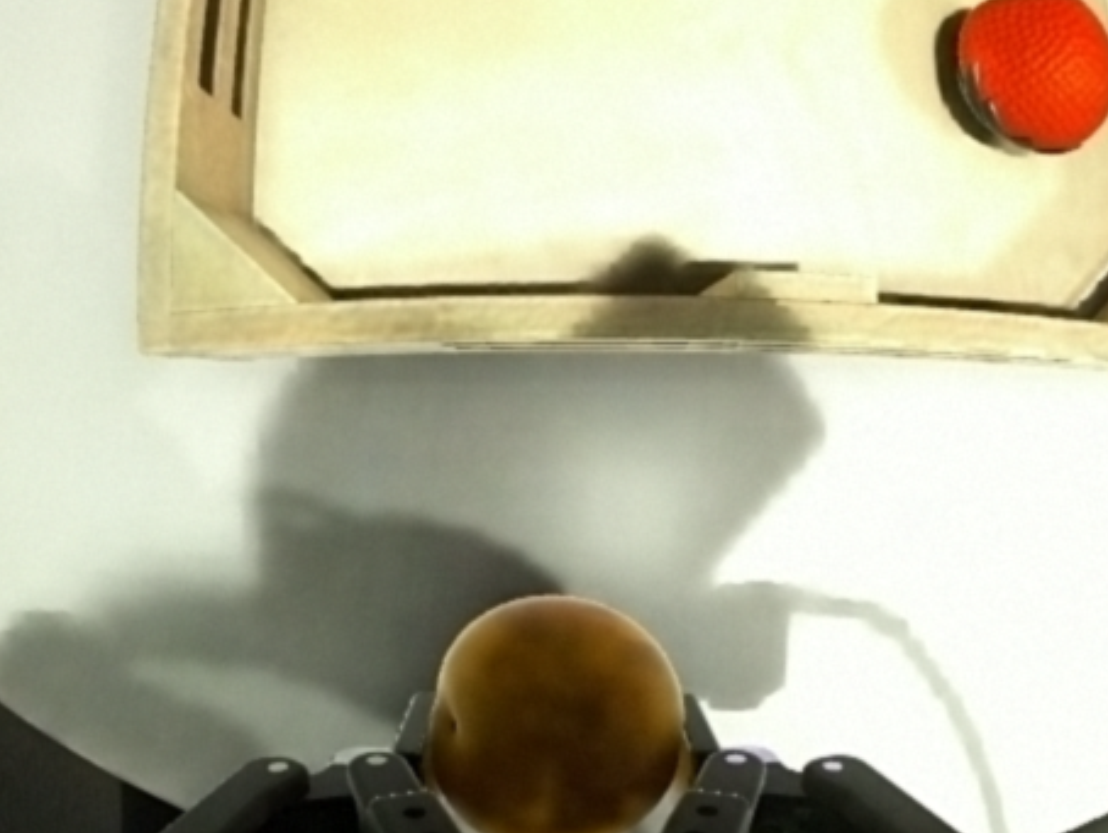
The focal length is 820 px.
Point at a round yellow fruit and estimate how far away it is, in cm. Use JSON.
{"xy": [584, 748], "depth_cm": 15.5}
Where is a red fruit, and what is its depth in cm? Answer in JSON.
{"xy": [1053, 54], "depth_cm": 15.4}
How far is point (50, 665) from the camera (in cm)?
22.5
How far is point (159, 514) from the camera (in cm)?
21.8
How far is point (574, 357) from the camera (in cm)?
21.0
